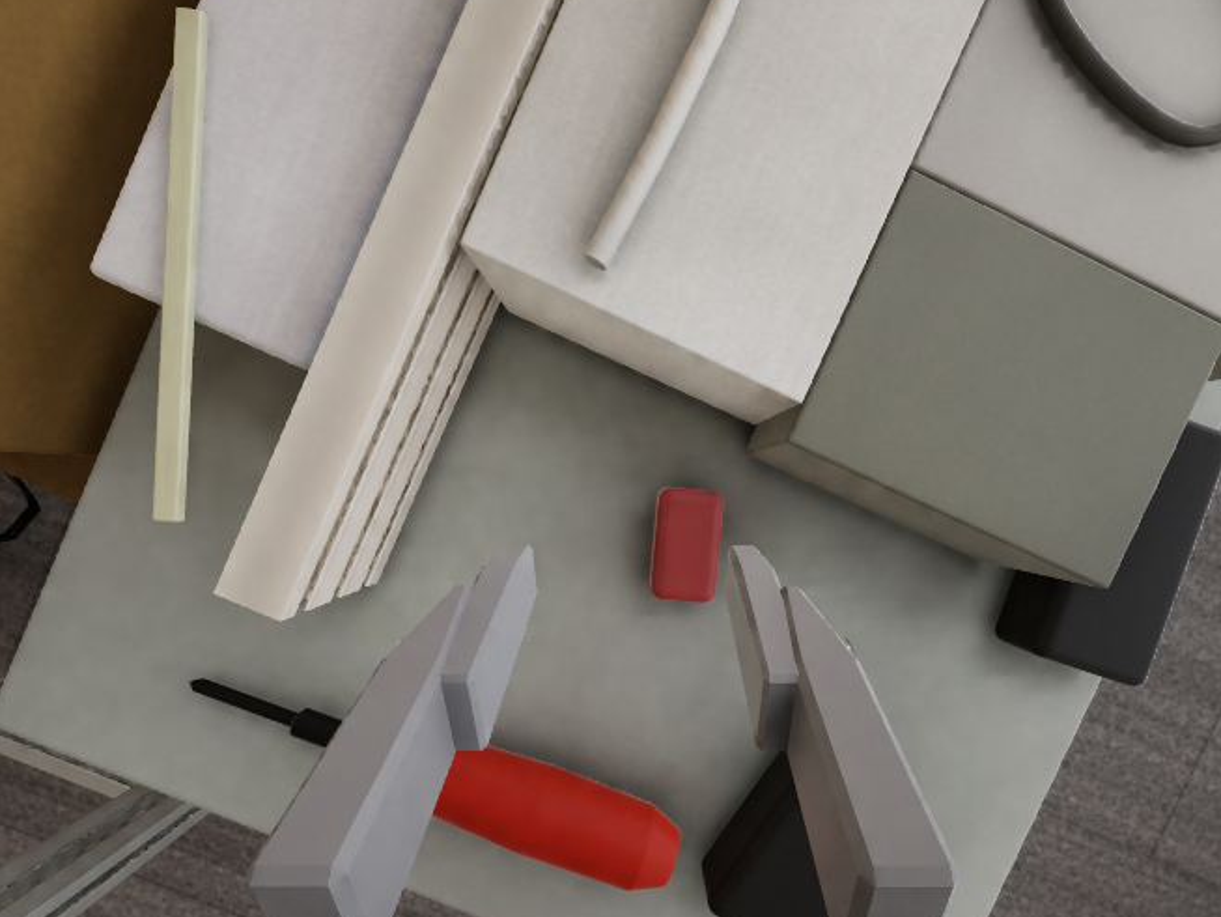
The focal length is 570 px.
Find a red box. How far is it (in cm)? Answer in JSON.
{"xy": [693, 531], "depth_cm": 22.3}
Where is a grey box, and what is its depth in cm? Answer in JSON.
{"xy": [977, 376], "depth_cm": 18.5}
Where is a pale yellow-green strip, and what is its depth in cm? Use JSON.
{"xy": [172, 495], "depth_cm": 18.4}
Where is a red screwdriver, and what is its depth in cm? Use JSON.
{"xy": [574, 835], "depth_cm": 22.1}
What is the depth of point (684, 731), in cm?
25.7
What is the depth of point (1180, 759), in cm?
73.5
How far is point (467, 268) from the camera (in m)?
0.198
